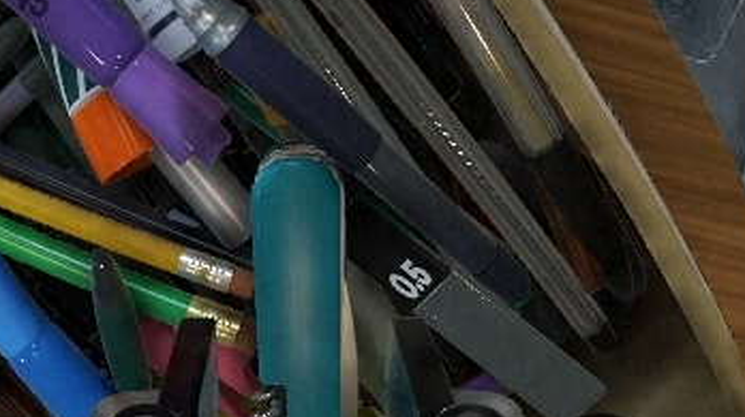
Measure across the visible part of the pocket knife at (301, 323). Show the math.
Real size ≈ 2.2 cm
Edge pixels: (257, 323), (355, 323)
Size in pixels = 355 - 257 = 98 px
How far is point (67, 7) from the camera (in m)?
0.170
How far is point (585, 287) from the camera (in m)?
0.179
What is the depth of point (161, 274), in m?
0.231
